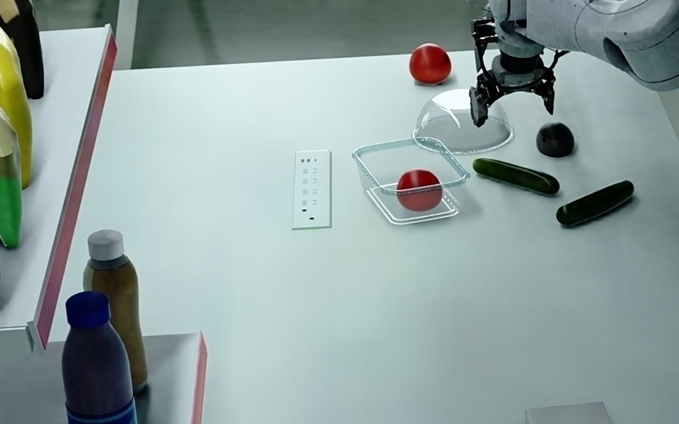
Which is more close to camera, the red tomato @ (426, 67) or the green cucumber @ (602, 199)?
green cucumber
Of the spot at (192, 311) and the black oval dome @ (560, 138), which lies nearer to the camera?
spot at (192, 311)
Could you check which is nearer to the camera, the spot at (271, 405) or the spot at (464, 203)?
spot at (271, 405)
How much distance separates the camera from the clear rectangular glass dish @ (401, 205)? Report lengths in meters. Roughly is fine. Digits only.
2.8
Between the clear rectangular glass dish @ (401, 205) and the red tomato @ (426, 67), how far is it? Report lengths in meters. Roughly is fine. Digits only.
0.6
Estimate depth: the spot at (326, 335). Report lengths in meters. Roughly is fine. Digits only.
2.5
